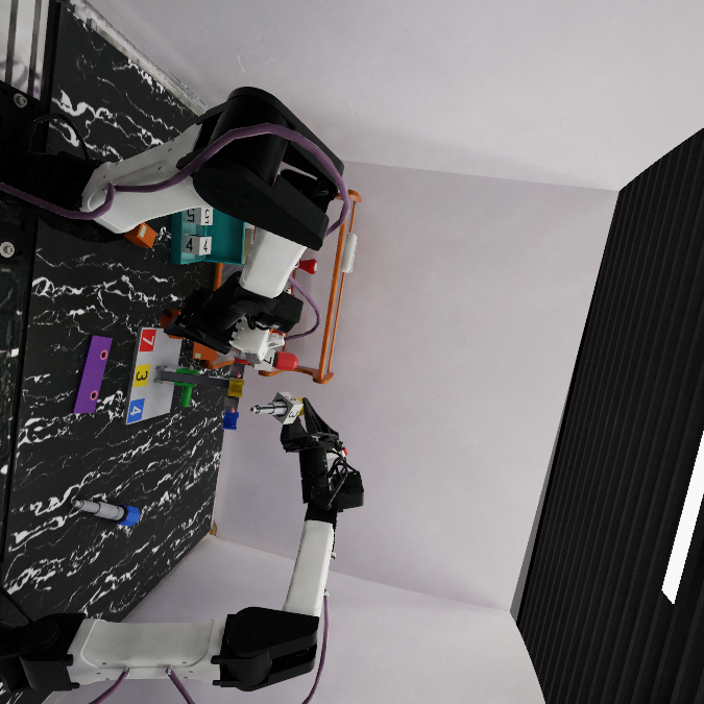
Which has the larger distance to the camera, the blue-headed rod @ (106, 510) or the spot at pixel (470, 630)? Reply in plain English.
In this photo, of the blue-headed rod @ (106, 510) and the spot at pixel (470, 630), the more distant one is the spot at pixel (470, 630).
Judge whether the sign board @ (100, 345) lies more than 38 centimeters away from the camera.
Yes.
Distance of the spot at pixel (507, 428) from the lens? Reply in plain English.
The z-distance from the camera to the spot at pixel (507, 428) is 122.8 centimeters.
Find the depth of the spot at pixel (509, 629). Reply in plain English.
By my estimate, the spot at pixel (509, 629) is 118.6 centimeters from the camera.
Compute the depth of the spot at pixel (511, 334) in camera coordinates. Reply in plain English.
The spot at pixel (511, 334) has a depth from the camera of 119.6 centimeters.
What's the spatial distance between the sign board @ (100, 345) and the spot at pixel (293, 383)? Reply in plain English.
The vector from the sign board @ (100, 345) to the spot at pixel (293, 383) has a length of 63.7 centimeters.
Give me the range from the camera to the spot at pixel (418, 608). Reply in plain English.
The z-distance from the camera to the spot at pixel (418, 608) is 122.9 centimeters.
